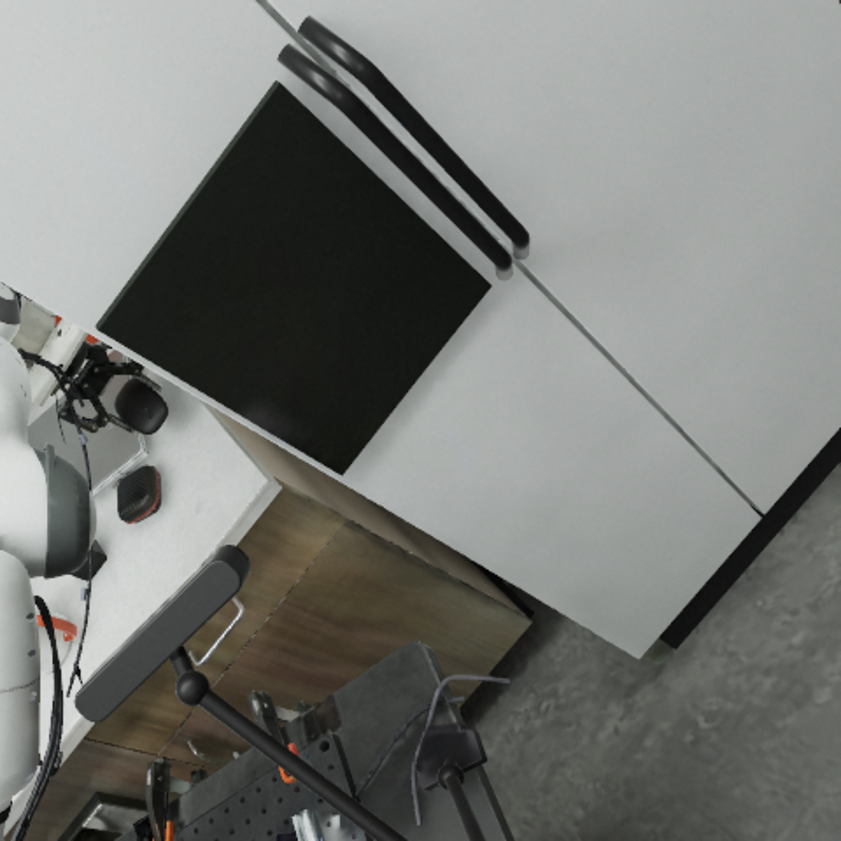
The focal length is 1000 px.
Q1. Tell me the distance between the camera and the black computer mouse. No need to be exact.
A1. around 1.4 meters

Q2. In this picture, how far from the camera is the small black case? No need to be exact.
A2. around 1.4 meters

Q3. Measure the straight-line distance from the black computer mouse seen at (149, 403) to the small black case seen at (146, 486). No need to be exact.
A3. around 0.1 meters

